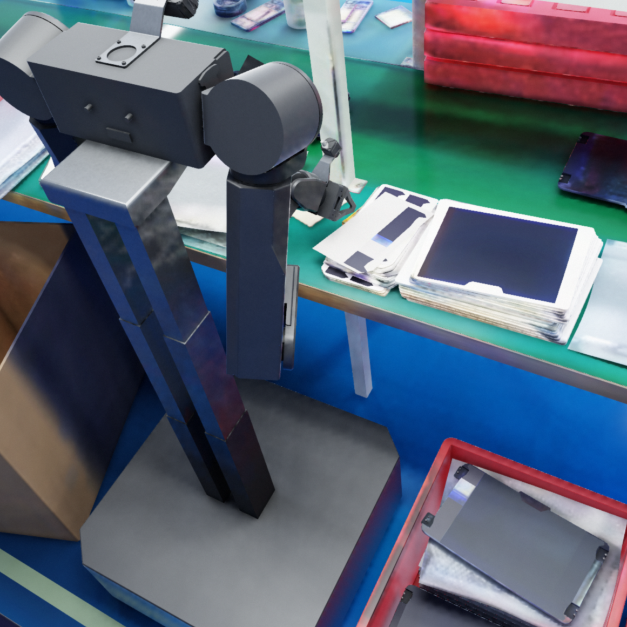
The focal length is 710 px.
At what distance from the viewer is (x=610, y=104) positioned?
1.558 m

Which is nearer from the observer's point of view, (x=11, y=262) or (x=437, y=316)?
(x=437, y=316)

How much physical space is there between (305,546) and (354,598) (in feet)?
0.847

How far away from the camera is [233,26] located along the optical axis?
79.98 inches

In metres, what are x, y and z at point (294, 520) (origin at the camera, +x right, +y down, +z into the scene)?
(-0.043, 0.472, 1.639)

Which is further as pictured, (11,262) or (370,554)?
(11,262)

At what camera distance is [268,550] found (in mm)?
1601

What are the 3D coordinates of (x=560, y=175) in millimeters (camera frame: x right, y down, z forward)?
(508, -285, 1463)

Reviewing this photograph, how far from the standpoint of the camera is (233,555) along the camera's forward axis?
1603mm

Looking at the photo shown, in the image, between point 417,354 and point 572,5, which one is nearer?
point 572,5

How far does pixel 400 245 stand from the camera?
133.0 centimetres

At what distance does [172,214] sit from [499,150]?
81.8 centimetres

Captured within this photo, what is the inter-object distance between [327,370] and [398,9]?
1.062m

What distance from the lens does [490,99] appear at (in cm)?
166.2

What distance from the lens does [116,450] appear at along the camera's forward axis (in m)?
2.101

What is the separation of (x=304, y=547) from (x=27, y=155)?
1108mm

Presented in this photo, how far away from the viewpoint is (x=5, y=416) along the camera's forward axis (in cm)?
157.7
